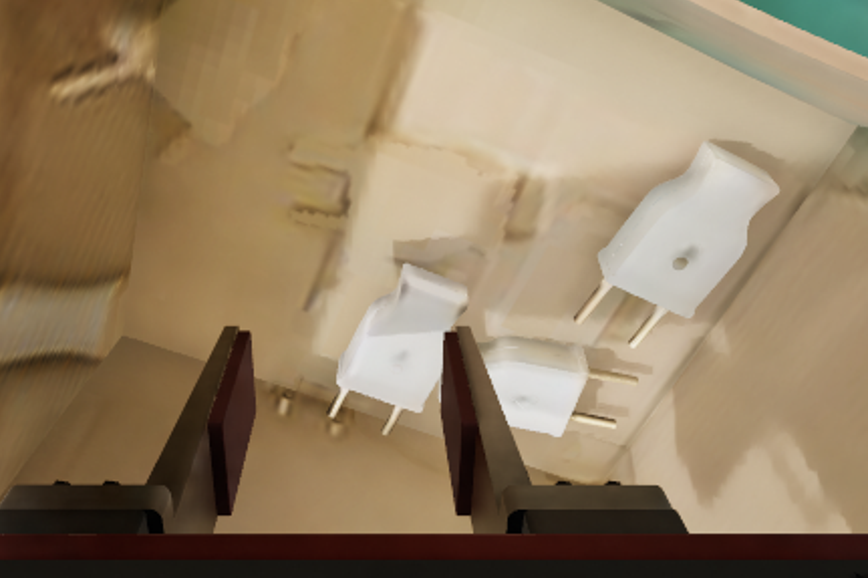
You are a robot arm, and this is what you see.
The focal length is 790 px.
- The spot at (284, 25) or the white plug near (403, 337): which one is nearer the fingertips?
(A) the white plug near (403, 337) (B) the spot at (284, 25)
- (A)
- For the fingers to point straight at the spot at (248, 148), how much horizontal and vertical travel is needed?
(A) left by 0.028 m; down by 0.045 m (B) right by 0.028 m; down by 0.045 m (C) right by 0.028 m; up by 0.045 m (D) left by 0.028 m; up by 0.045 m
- (D)
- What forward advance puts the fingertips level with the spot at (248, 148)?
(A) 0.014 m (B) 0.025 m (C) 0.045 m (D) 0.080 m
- (C)
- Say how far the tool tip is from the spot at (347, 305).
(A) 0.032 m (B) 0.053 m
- (B)
